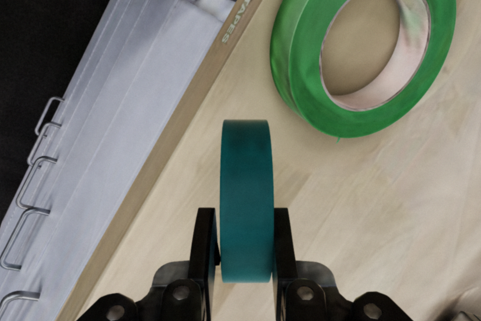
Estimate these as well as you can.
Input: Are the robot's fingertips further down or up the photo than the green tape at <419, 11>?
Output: down
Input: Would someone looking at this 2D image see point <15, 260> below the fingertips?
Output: yes
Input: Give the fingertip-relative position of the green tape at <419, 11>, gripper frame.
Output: right: 10.8 centimetres, up: 6.8 centimetres and forward: 11.7 centimetres
